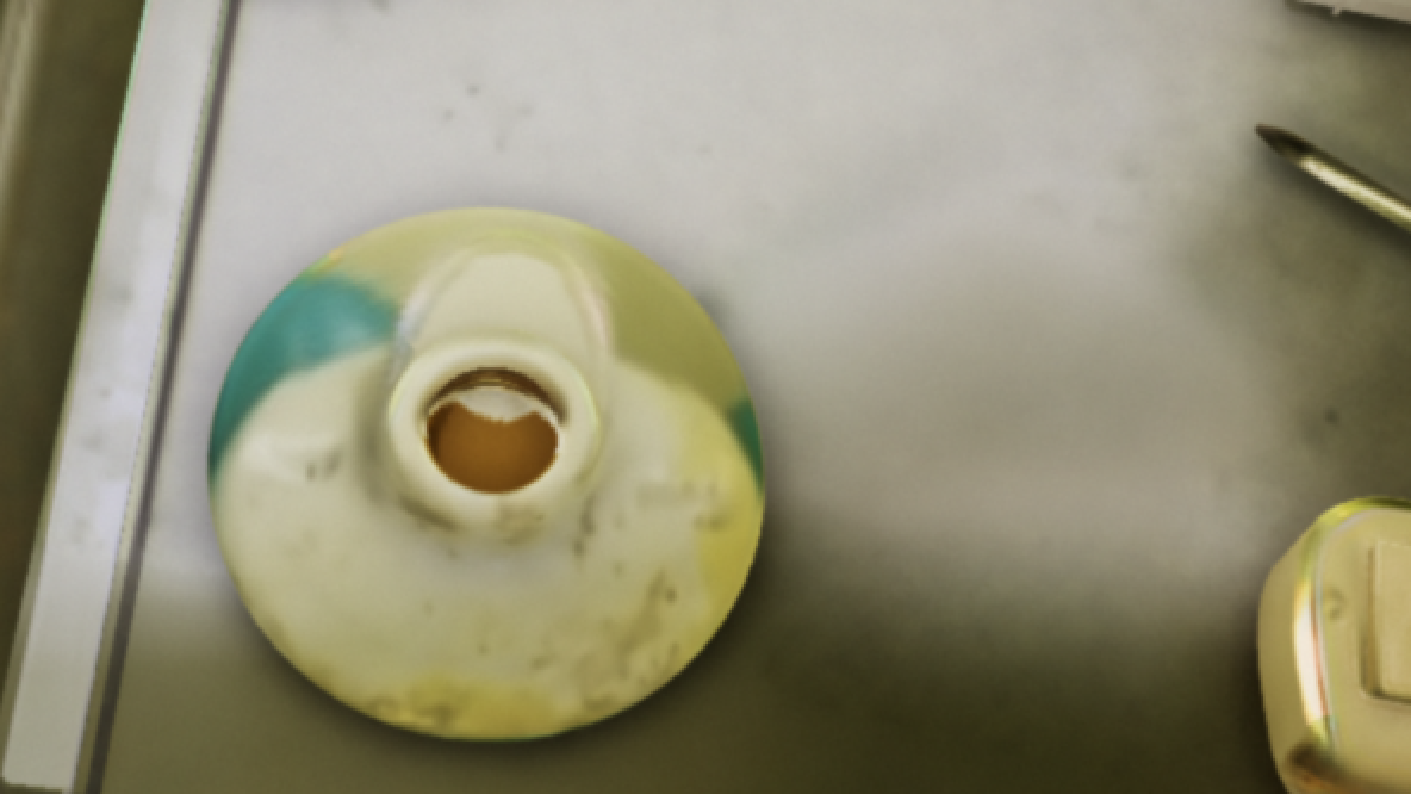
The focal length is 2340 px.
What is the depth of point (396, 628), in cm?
46.1
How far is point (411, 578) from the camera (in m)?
0.462
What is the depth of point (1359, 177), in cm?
51.2
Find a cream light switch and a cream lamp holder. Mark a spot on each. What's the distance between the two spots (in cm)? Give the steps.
Cream light switch: at (1357, 680), depth ≈ 45.3 cm
Cream lamp holder: at (577, 506), depth ≈ 46.1 cm
Difference in the image plane ≈ 15.5 cm
Depth difference = 46.1 - 45.3 = 0.8 cm
Total distance = √(difference in the image plane² + depth difference²) = √(15.5² + 0.8²) = 15.5 cm
